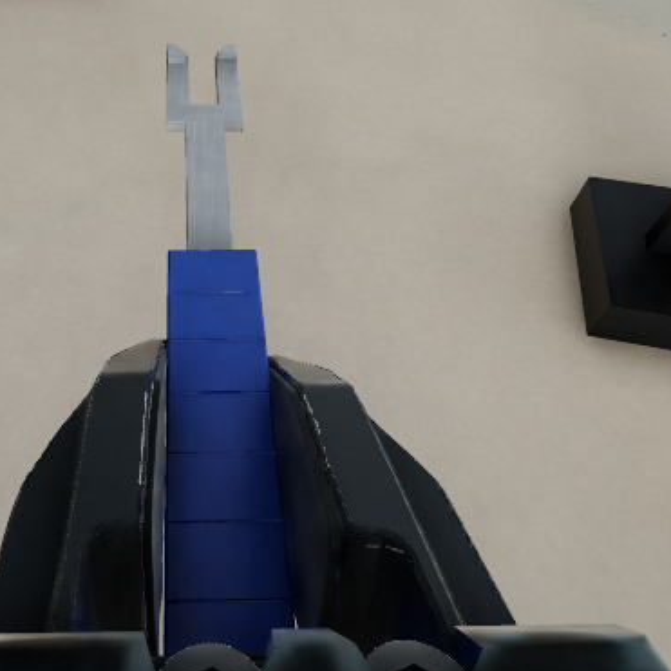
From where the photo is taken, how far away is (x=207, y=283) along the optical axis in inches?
4.17

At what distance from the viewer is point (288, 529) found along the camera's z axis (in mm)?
86

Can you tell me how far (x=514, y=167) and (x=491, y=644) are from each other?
0.238 metres

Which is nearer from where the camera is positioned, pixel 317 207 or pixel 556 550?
pixel 556 550

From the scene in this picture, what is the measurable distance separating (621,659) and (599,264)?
0.190m

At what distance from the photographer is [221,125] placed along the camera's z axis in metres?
0.143

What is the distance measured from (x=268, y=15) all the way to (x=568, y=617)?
0.267 metres

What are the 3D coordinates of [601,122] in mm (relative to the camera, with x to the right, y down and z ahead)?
(98, -82, 276)

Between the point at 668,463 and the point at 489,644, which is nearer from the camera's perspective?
the point at 489,644

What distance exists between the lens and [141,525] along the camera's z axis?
0.059 metres

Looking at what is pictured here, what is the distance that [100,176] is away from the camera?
0.217 meters

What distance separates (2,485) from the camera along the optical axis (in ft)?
0.480

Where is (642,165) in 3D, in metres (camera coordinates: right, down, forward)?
(0.107, -0.062, 0.262)

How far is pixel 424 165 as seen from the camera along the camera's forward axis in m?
0.245

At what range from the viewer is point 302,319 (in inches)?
7.65

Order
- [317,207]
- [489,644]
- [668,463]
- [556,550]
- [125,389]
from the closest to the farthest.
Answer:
1. [489,644]
2. [125,389]
3. [556,550]
4. [668,463]
5. [317,207]

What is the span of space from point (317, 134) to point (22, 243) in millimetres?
119
